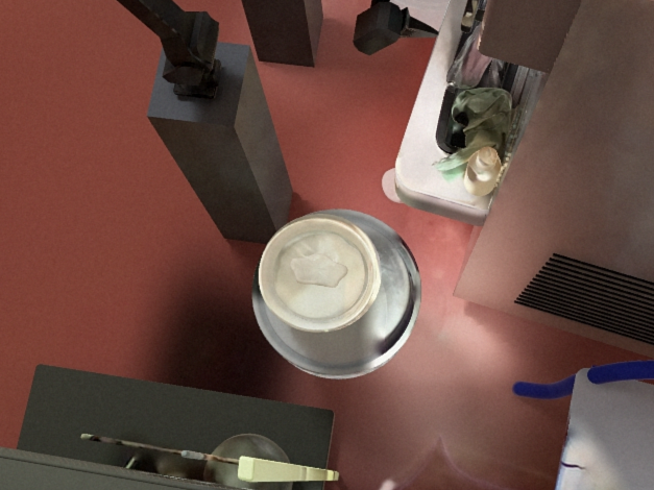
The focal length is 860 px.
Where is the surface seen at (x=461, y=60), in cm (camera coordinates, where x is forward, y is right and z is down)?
(132.2, 20.5, -28.1)

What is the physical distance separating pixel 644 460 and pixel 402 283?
52.3cm

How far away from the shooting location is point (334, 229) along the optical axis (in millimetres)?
1535

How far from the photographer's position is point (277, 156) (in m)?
1.764

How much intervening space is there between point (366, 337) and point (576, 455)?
42.5 centimetres

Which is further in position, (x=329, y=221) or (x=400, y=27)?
(x=329, y=221)

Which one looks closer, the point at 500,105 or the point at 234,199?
the point at 500,105

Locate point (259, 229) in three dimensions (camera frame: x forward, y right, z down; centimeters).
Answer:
(188.8, -14.9, -3.3)

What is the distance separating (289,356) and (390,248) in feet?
0.895

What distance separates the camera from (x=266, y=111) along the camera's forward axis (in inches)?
61.96

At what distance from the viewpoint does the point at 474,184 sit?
4.025ft

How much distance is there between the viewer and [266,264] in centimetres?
146.6

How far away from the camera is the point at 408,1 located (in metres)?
1.866

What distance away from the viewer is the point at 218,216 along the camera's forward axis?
6.018 ft

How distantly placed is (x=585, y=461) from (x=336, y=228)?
60.3cm

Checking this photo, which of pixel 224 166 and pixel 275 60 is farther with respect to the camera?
pixel 275 60

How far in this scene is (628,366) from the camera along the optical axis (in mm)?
1491

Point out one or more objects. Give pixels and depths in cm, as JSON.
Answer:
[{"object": "green cloth", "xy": [487, 124], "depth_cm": 125.8}, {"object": "cream bottle", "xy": [479, 182], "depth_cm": 121.4}]
